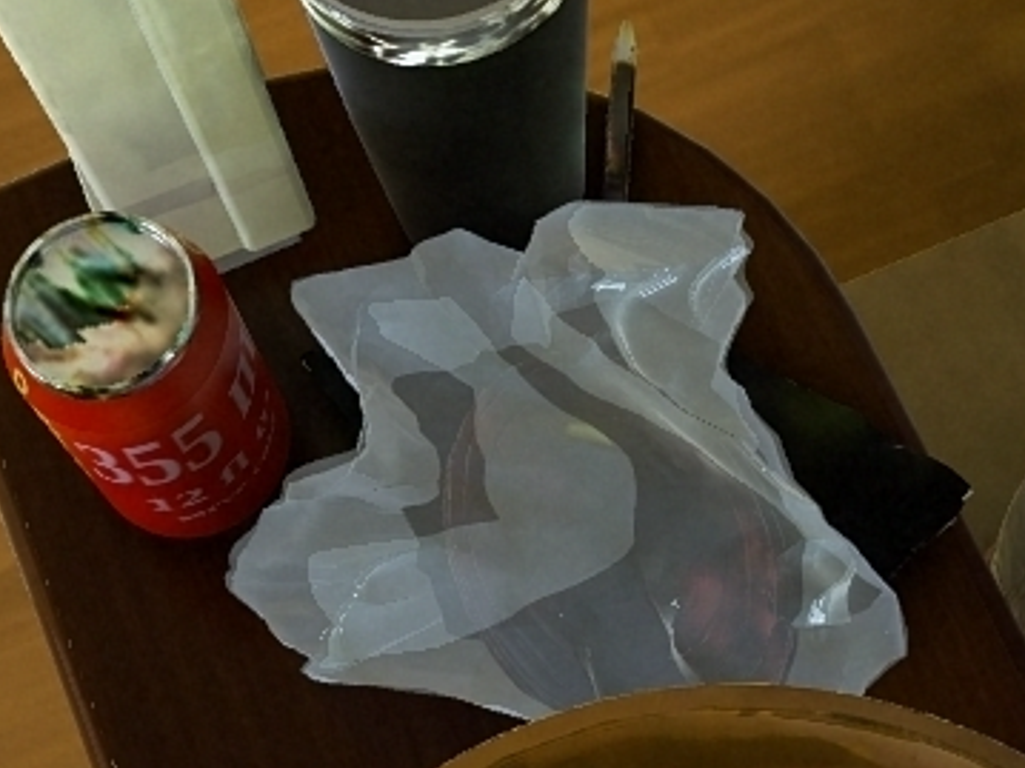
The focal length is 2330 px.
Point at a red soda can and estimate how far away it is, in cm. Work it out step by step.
Pixel: (124, 392)
Opposite edges: (48, 427), (242, 322)
Apparent span = √((242 − 48)² + (427 − 322)²) = 221 px
Physical span ≈ 6.3 cm
Depth = focal length × physical span ÷ apparent span = 2330 × 6.3 ÷ 221 = 66.4 cm
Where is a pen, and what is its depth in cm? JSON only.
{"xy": [618, 115], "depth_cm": 78.4}
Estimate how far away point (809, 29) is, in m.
1.94
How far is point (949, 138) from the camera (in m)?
1.89
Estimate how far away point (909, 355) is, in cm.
90.8
